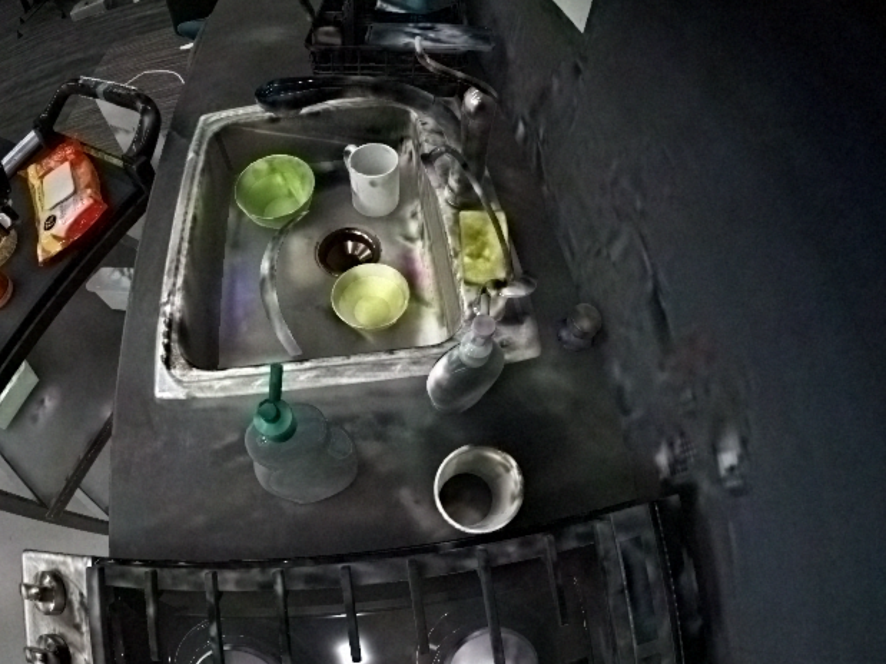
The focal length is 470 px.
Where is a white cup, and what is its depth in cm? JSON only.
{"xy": [382, 193], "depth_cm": 75.8}
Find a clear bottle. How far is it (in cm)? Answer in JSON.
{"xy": [299, 460], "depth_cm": 32.9}
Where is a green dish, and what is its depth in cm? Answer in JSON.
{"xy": [279, 181], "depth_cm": 80.4}
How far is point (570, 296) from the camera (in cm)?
59.9
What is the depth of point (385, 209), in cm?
79.7
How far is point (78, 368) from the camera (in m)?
0.92
